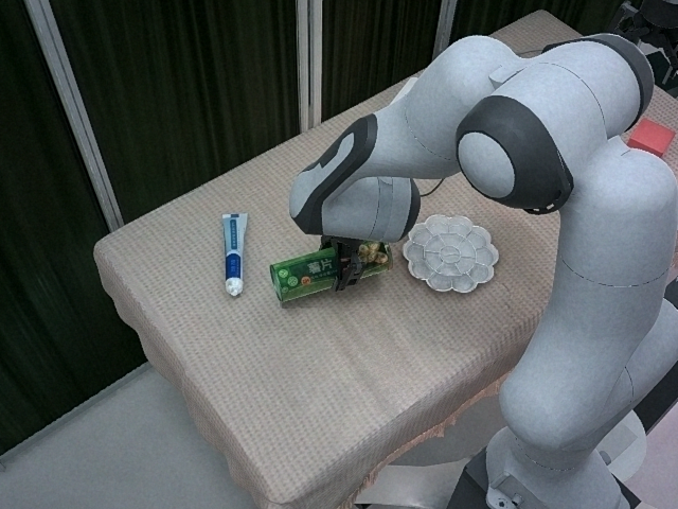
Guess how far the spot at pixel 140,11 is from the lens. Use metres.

1.31

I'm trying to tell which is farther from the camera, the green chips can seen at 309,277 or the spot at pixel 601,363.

green chips can seen at 309,277

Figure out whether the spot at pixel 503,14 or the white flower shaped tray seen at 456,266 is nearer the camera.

white flower shaped tray seen at 456,266

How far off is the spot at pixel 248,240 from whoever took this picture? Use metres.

1.43

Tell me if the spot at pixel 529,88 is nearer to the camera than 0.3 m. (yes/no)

No.

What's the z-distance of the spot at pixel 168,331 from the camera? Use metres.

1.31

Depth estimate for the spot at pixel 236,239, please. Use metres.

1.41

